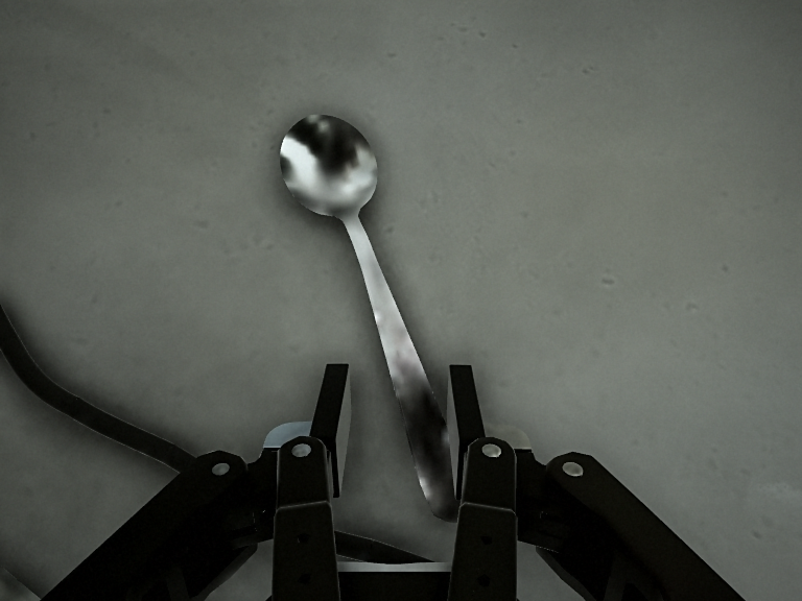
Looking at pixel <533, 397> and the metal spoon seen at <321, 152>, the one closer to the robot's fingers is pixel <533, 397>.
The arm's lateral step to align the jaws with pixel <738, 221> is thirteen centimetres to the right.
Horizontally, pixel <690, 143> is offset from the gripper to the right.
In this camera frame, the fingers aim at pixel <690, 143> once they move up.
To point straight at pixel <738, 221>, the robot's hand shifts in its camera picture up.
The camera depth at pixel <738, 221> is twenty-two centimetres.
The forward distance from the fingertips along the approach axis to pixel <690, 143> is eight centimetres.
